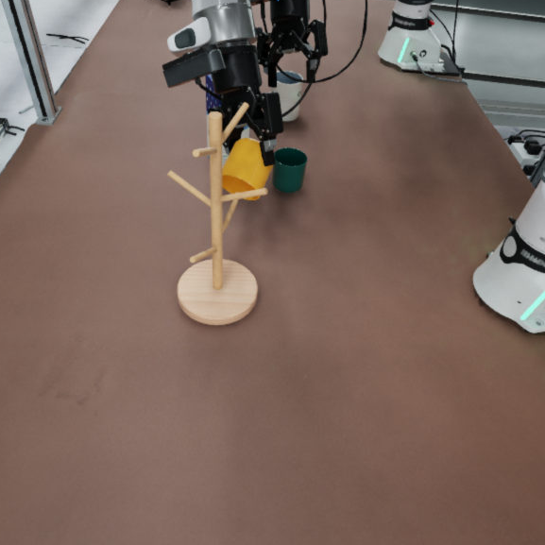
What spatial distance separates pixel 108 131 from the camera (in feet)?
3.706

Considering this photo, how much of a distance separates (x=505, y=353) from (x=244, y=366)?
431 mm

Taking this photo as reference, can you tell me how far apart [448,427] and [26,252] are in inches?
29.78

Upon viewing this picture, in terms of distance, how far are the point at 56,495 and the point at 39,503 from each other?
0.063 feet

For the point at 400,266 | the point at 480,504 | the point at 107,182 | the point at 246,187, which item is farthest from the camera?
the point at 107,182

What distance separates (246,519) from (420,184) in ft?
2.661

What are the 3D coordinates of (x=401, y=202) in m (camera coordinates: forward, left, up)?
(1.025, -0.287, 0.155)

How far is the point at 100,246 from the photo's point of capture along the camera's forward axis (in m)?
0.863

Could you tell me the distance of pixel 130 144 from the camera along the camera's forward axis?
109.8 centimetres

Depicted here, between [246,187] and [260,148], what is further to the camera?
[246,187]

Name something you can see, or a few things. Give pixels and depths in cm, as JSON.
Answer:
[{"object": "green mug", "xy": [287, 172], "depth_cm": 96.8}, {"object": "wooden mug stand", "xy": [201, 294], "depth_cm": 77.4}]

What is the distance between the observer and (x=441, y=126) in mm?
1281

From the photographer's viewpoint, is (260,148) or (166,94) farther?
(166,94)

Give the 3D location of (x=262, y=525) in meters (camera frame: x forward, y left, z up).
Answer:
(0.562, 0.012, -0.303)

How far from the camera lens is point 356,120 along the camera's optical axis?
49.81 inches

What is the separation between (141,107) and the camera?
1223mm

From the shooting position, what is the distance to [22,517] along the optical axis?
0.551 m

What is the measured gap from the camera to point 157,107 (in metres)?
1.230
